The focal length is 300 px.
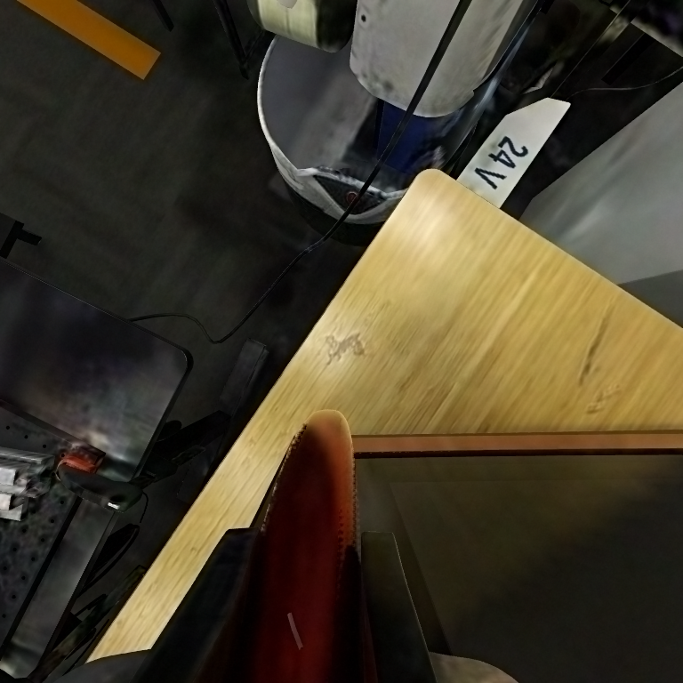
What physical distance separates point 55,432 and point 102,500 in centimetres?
11.4

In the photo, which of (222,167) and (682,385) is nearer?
(682,385)

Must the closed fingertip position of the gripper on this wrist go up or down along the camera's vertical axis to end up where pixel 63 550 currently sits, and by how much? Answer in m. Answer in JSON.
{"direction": "down", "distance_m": 0.210}

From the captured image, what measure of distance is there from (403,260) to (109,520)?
47.0cm

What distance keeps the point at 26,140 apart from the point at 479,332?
1.790 m

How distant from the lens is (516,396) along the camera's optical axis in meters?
0.293

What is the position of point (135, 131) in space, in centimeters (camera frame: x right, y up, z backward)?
(-79.3, 81.0, -115.6)

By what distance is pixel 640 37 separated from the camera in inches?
38.19

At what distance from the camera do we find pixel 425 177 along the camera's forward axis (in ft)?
0.986

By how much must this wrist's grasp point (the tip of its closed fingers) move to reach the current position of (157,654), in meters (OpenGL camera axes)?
(-0.016, 0.012, 0.028)

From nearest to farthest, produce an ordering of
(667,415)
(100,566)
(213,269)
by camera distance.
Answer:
(667,415) → (100,566) → (213,269)

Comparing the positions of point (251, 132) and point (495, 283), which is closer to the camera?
point (495, 283)

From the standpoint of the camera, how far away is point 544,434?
252mm

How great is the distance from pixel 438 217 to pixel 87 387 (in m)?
0.460

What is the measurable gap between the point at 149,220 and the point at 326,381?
121.9 centimetres

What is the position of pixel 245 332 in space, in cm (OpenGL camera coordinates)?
(-36.0, 3.5, -113.0)

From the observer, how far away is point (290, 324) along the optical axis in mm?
1127

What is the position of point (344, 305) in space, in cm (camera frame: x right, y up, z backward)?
(0.3, 3.6, -30.0)

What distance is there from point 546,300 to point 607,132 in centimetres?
135.7

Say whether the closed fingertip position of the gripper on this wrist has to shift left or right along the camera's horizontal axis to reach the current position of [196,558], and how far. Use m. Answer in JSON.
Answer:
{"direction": "left", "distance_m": 0.137}

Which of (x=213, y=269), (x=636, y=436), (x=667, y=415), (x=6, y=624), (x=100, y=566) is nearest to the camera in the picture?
(x=636, y=436)

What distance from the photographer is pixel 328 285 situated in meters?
1.127

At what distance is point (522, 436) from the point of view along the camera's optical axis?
0.248m

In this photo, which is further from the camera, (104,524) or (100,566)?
(100,566)

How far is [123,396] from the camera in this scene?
1.234ft

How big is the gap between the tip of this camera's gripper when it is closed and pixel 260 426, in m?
0.248

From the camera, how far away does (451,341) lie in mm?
296
